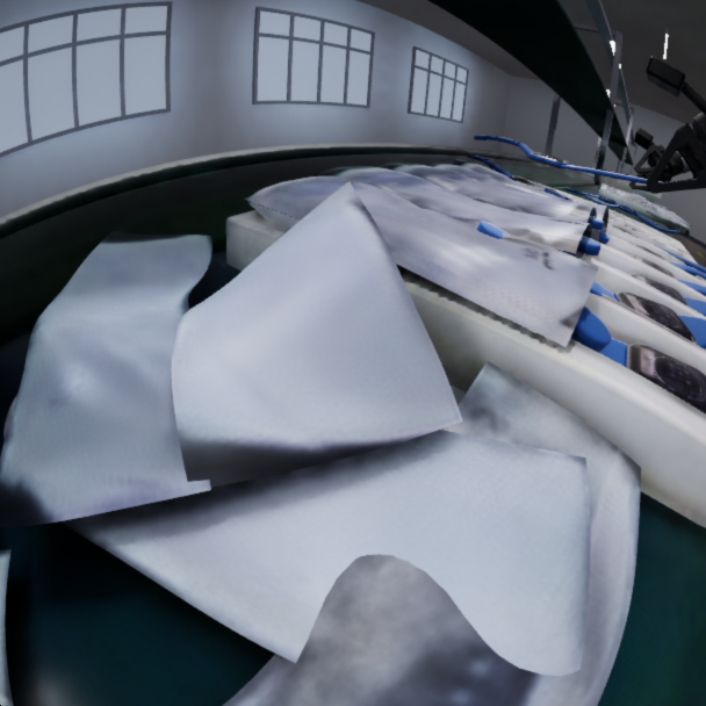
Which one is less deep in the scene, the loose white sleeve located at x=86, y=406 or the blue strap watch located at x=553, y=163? The loose white sleeve.
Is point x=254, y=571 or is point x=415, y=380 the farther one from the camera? Point x=415, y=380.
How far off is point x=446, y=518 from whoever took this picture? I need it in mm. 61 mm.
